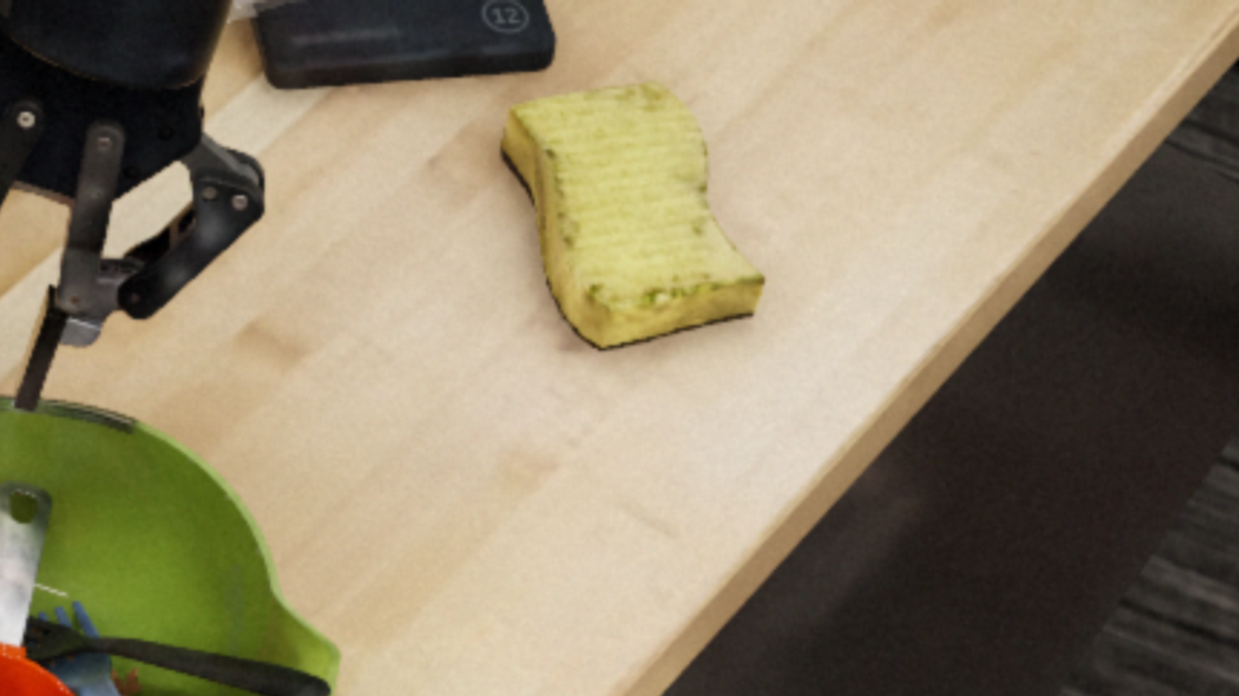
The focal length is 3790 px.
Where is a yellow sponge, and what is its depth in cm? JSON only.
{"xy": [593, 176], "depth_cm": 147.1}
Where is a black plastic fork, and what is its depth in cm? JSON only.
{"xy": [70, 639], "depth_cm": 129.8}
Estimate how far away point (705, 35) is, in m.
1.568
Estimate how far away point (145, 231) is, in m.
1.470
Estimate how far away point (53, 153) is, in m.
1.178
